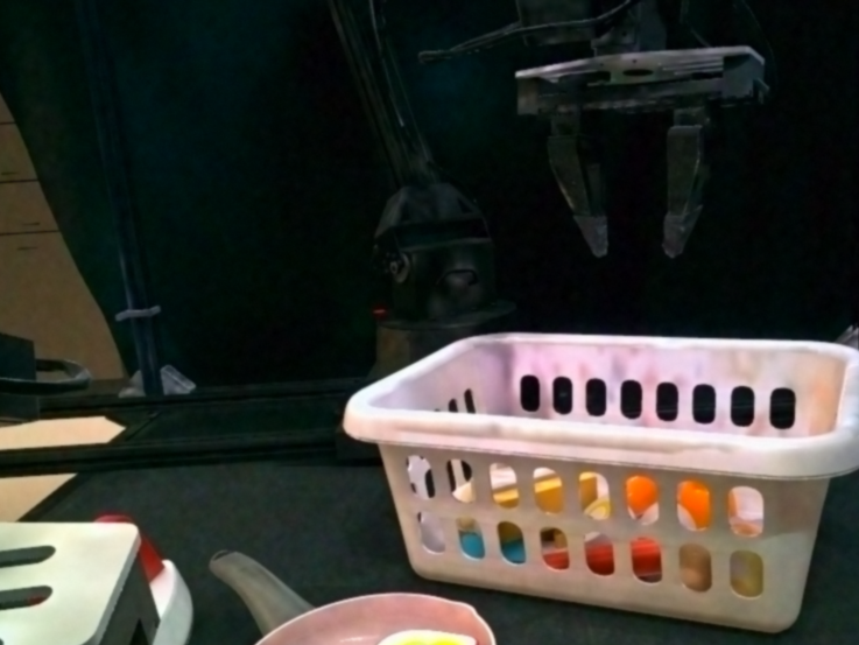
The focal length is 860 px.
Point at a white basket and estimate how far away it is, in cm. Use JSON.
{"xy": [791, 456], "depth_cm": 37.0}
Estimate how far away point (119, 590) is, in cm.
18.3
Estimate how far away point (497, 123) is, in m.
0.922
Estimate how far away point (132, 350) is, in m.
0.916
